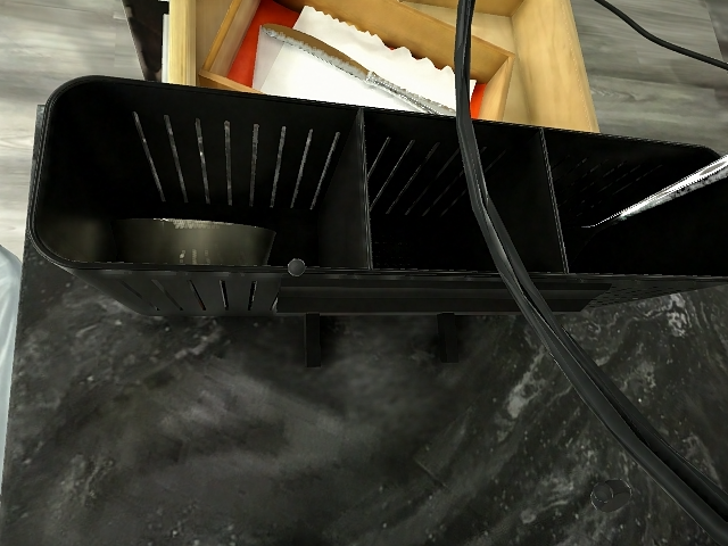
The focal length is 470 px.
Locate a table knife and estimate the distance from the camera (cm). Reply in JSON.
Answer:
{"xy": [283, 35], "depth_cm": 45.0}

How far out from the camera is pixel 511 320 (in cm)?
28.1

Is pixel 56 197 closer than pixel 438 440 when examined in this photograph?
Yes

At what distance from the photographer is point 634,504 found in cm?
27.1

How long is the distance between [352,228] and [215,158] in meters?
0.065

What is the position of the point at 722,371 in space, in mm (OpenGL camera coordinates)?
(240, -66, -312)

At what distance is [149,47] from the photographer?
71.0 centimetres

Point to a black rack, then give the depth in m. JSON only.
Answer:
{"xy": [85, 150], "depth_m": 0.161}

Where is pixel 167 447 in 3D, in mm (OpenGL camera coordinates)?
(-92, -82, -218)

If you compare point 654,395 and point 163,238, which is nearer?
point 163,238

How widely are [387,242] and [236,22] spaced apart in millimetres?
276

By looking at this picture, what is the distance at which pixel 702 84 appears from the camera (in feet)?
5.603

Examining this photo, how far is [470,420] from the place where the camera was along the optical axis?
259mm

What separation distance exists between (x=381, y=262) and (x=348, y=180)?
0.259 ft

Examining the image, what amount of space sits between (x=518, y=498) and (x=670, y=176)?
182mm

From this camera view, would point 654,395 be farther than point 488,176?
Yes

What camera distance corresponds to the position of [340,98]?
45.4 centimetres

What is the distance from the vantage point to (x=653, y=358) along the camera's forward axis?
0.300 metres

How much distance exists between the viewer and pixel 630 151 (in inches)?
7.83
